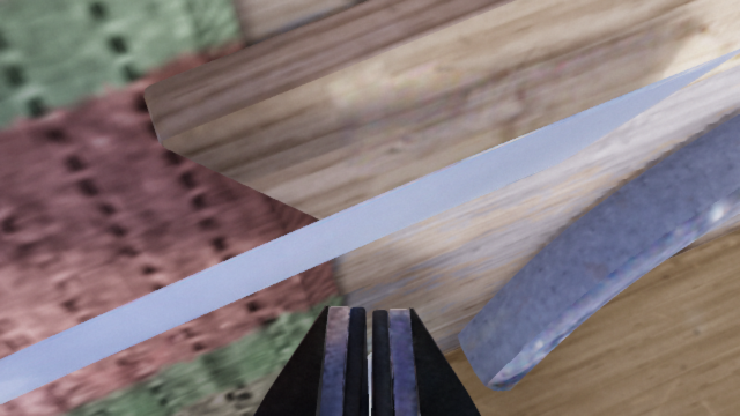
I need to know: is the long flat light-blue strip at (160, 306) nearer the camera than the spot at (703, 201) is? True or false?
true
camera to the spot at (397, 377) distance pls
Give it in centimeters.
10.1 cm
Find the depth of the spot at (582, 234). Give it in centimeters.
13.2 cm
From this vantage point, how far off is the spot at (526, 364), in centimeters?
13.9 cm
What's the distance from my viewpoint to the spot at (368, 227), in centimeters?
9.0 cm
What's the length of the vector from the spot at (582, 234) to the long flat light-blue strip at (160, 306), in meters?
0.079 m
